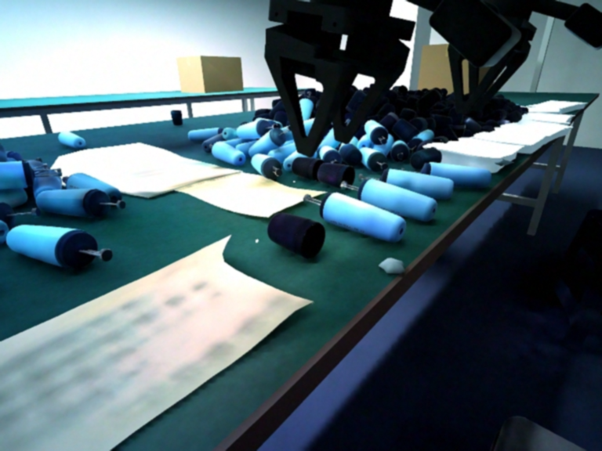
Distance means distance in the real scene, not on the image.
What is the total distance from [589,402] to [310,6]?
4.542 ft

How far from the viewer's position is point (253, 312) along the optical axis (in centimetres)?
23.3

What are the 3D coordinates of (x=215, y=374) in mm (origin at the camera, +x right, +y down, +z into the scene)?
(-49, 87, 193)

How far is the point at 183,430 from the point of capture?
16.4 centimetres

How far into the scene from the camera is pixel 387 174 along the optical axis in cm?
46.1

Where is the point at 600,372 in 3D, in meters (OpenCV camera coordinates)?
(1.016, 0.498, 1.126)

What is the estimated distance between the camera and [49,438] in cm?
15.9

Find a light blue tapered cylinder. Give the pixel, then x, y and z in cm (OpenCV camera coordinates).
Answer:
[369,215], at (7.0, -1.0, 34.1)

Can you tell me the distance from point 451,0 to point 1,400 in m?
0.324

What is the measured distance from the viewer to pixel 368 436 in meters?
0.938

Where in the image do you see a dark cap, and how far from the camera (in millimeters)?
(308,241), 331 millimeters

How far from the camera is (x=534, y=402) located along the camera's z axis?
1.026 meters

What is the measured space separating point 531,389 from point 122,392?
1296 mm

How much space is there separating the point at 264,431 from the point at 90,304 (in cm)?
15.7

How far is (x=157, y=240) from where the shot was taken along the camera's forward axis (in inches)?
13.96

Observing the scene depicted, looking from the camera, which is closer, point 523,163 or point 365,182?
point 365,182

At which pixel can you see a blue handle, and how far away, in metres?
[92,200], 0.396 metres

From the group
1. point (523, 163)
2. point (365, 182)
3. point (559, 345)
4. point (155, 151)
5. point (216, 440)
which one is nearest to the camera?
point (216, 440)

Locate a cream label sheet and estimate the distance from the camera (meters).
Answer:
(87, 401), 0.177 meters

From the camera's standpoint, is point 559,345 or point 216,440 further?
point 559,345

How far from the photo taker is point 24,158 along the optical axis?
731 mm
